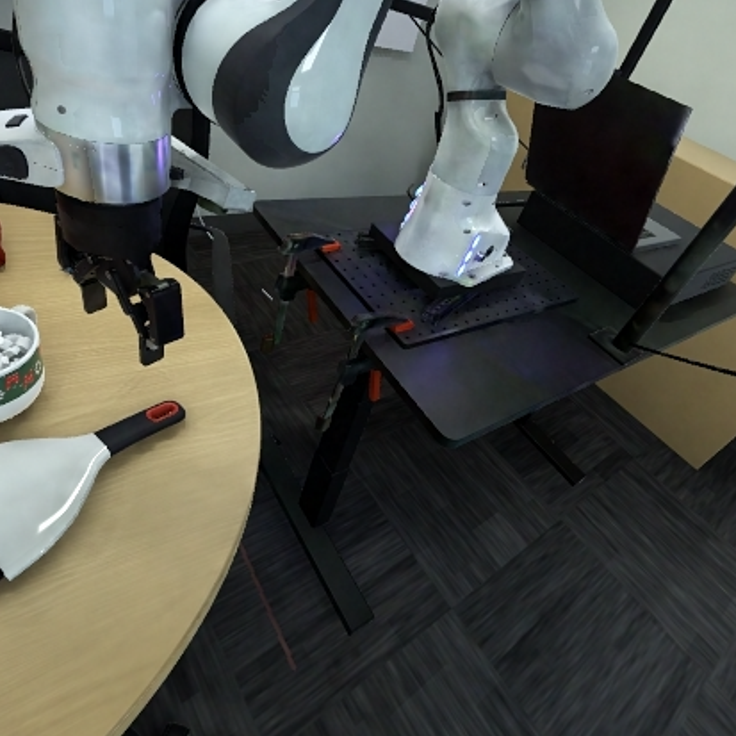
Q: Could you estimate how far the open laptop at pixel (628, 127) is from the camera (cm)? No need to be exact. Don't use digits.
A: Eighty-three centimetres.
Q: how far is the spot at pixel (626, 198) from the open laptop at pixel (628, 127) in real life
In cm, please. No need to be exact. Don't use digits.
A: Fourteen centimetres.
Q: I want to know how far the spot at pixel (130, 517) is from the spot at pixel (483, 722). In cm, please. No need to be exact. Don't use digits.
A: Ninety-eight centimetres.
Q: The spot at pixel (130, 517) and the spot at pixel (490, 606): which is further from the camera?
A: The spot at pixel (490, 606).
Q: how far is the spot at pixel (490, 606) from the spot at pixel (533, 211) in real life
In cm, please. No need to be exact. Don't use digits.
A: Ninety-nine centimetres.
